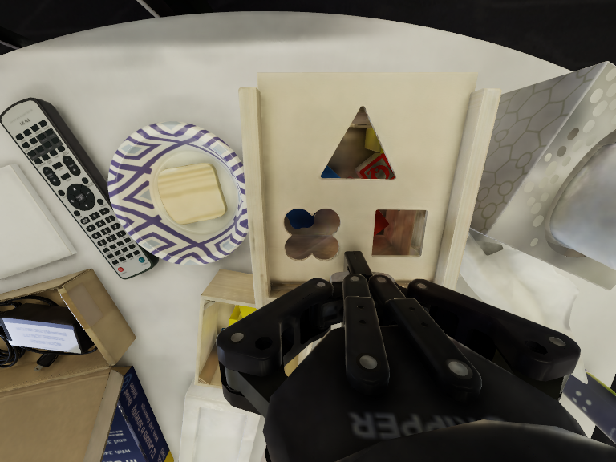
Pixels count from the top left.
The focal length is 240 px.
Say which is nearer to the lens: the spot at pixel <332, 297> or the spot at pixel <138, 208>. Use a full sentence. Answer: The nearer to the camera, of the spot at pixel <332, 297> and the spot at pixel <138, 208>, is the spot at pixel <332, 297>.
Say which is nearer to the lens: the spot at pixel <545, 330> or the remote control at <75, 193>. Use a full sentence. Answer: The nearer to the camera, of the spot at pixel <545, 330> and the remote control at <75, 193>, is the spot at pixel <545, 330>.
Say which is nearer to the lens: the spot at pixel <156, 443> or the wooden toy toast slice at <184, 192>. Use a full sentence. Answer: The nearer to the camera, of the spot at pixel <156, 443> and the wooden toy toast slice at <184, 192>, is the wooden toy toast slice at <184, 192>.
Say which is nearer to the lens: the spot at pixel <517, 66> or the spot at pixel <414, 293>. Use a full sentence. Answer: The nearer to the camera, of the spot at pixel <517, 66> and the spot at pixel <414, 293>, is the spot at pixel <414, 293>.
